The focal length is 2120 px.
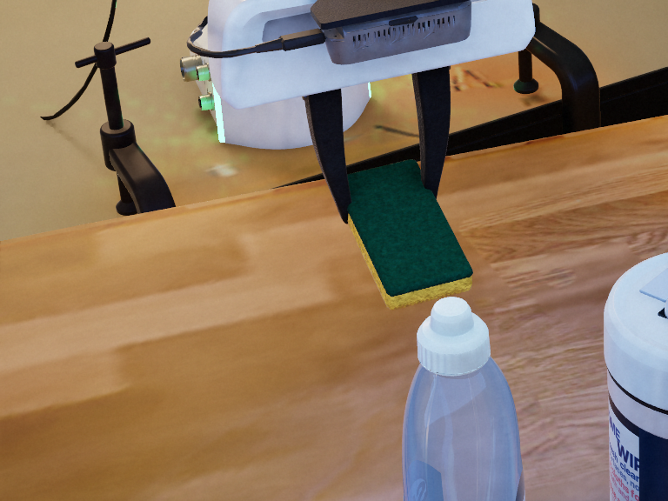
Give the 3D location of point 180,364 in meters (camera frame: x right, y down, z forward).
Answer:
(-0.102, 0.076, 1.404)

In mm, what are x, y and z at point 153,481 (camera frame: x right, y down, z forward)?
(-111, 142, 1306)

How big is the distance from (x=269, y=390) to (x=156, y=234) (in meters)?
0.21

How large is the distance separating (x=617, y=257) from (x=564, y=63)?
1.339 feet

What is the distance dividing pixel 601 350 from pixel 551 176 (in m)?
0.22

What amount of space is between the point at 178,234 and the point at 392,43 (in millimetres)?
360

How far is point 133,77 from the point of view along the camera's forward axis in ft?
6.58

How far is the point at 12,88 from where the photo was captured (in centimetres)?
200.8

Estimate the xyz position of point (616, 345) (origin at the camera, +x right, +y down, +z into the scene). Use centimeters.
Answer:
(14.1, 4.8, 105.8)

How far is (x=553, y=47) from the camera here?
1.85m

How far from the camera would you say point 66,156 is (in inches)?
74.51

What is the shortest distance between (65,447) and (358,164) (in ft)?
1.88

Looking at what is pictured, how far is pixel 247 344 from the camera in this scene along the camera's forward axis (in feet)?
4.65

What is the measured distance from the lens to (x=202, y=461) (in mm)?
1318

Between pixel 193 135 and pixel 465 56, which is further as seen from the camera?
pixel 193 135

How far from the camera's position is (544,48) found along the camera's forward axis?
73.02 inches

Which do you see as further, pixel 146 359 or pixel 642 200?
pixel 642 200

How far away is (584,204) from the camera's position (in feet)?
5.01

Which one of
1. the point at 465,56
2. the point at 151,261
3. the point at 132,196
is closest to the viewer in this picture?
the point at 465,56

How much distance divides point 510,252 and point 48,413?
1.127ft

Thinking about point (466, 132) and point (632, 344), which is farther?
point (466, 132)

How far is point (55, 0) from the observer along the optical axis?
2156 millimetres

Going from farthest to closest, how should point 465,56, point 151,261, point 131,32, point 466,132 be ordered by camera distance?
point 131,32 > point 466,132 > point 151,261 > point 465,56
